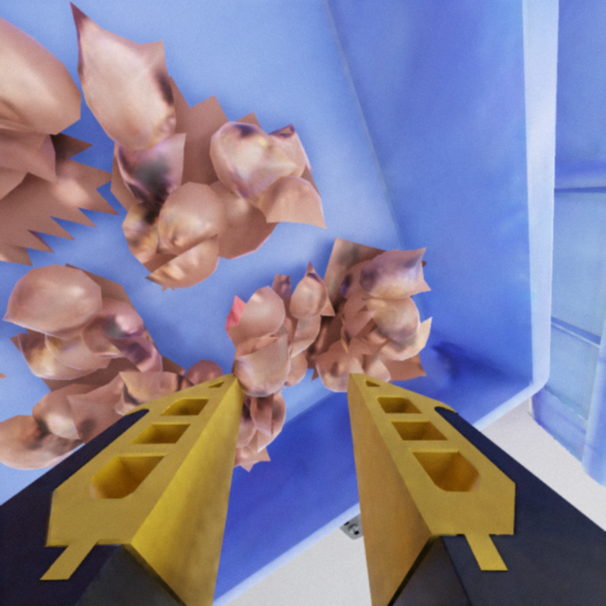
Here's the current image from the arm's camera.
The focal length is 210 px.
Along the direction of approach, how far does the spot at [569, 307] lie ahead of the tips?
Approx. 8.1 cm.
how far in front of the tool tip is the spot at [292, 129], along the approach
Approx. 5.9 cm.
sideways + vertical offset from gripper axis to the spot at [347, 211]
3.1 cm to the right; 6.3 cm up.
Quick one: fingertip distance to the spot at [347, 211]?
Approx. 10.1 cm.
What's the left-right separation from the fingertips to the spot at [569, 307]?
21.6 cm to the right.
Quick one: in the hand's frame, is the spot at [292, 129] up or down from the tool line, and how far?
10.0 cm up.
